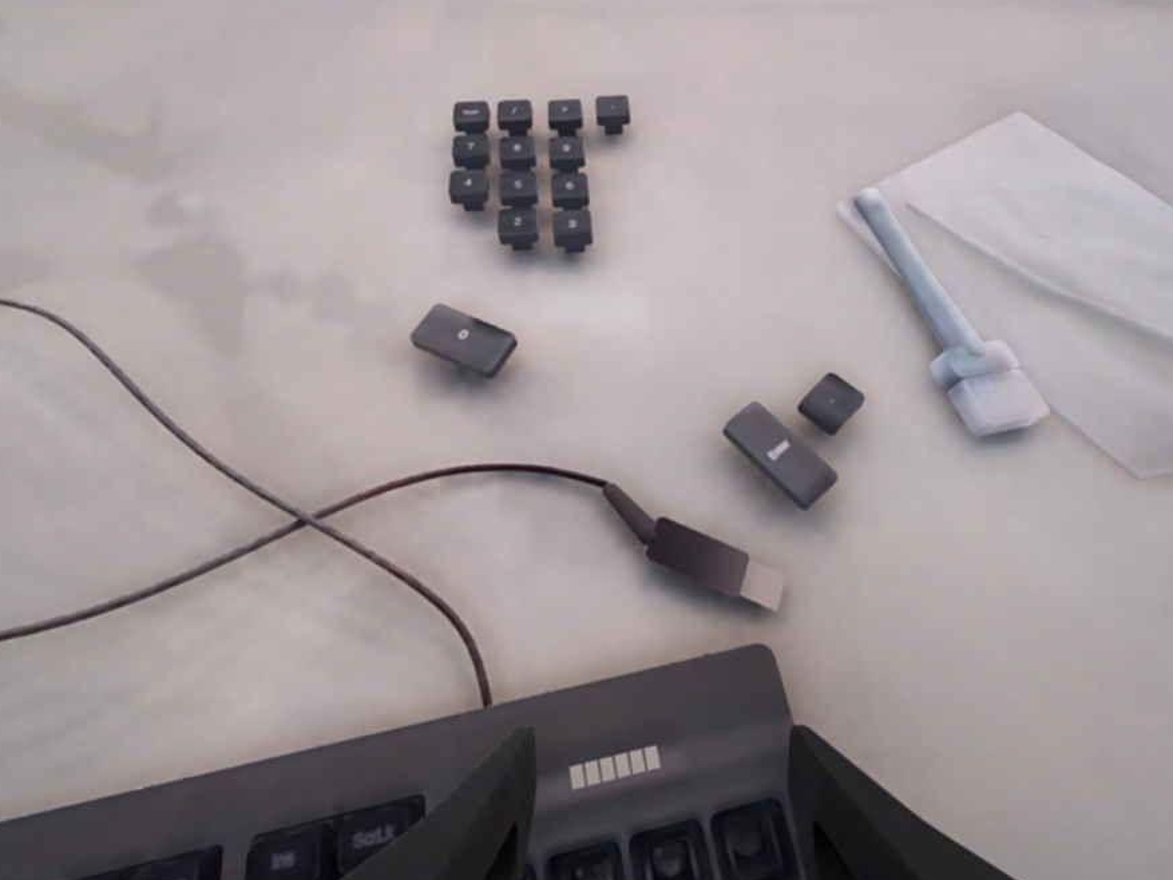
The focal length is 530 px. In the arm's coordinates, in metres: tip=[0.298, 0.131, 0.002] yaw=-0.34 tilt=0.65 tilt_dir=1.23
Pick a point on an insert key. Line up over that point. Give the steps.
Insert key: pixel (264, 865)
Going straight down, the gripper lands at: (657, 740)
Offset right in the image ≈ -0.085 m
Offset up in the image ≈ -0.024 m
Image right, in the arm's axes = (cos(yaw), sin(yaw)) = (cos(-0.34), sin(-0.34)) = (0.943, -0.333)
Image up, in the arm's axes = (-sin(yaw), cos(yaw)) = (0.333, 0.943)
Move = offset right × image right + offset up × image up = -0.085 × (0.943, -0.333) + (-0.024) × (0.333, 0.943) = (-0.088, 0.006) m
New position = tip + move = (0.298, 0.131) + (-0.088, 0.006) = (0.210, 0.137) m
Distance to move = √((-0.088)² + 0.006²) = 0.088 m
Lined up already (within 0.02 m)? 0.088 ≥ 0.02, so no
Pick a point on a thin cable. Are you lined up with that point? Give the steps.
Thin cable: pixel (486, 692)
Going straight down, the gripper lands at: (657, 740)
Offset right in the image ≈ -0.046 m
Offset up in the image ≈ 0.009 m
Image right, in the arm's axes = (cos(yaw), sin(yaw)) = (cos(-0.34), sin(-0.34)) = (0.943, -0.333)
Image up, in the arm's axes = (-sin(yaw), cos(yaw)) = (0.333, 0.943)
Move = offset right × image right + offset up × image up = -0.046 × (0.943, -0.333) + 0.009 × (0.333, 0.943) = (-0.040, 0.024) m
New position = tip + move = (0.298, 0.131) + (-0.040, 0.024) = (0.258, 0.155) m
Distance to move = √((-0.040)² + 0.024²) = 0.047 m
Lined up (within 0.02 m)? 0.047 ≥ 0.02, so no
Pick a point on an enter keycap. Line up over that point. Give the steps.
Enter keycap: pixel (776, 454)
Going straight down, the gripper lands at: (657, 740)
Offset right in the image ≈ 0.039 m
Offset up in the image ≈ 0.079 m
Image right, in the arm's axes = (cos(yaw), sin(yaw)) = (cos(-0.34), sin(-0.34)) = (0.943, -0.333)
Image up, in the arm's axes = (-sin(yaw), cos(yaw)) = (0.333, 0.943)
Move = offset right × image right + offset up × image up = 0.039 × (0.943, -0.333) + 0.079 × (0.333, 0.943) = (0.063, 0.062) m
New position = tip + move = (0.298, 0.131) + (0.063, 0.062) = (0.361, 0.193) m
Distance to move = √(0.063² + 0.062²) = 0.088 m
Lined up already (within 0.02 m)? 0.088 ≥ 0.02, so no
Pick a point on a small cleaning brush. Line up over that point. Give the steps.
Small cleaning brush: pixel (997, 405)
Going straight down, the gripper lands at: (657, 740)
Offset right in the image ≈ 0.118 m
Offset up in the image ≈ 0.098 m
Image right, in the arm's axes = (cos(yaw), sin(yaw)) = (cos(-0.34), sin(-0.34)) = (0.943, -0.333)
Image up, in the arm's axes = (-sin(yaw), cos(yaw)) = (0.333, 0.943)
Move = offset right × image right + offset up × image up = 0.118 × (0.943, -0.333) + 0.098 × (0.333, 0.943) = (0.144, 0.053) m
New position = tip + move = (0.298, 0.131) + (0.144, 0.053) = (0.442, 0.184) m
Distance to move = √(0.144² + 0.053²) = 0.153 m
Lined up already (within 0.02 m)? 0.153 ≥ 0.02, so no
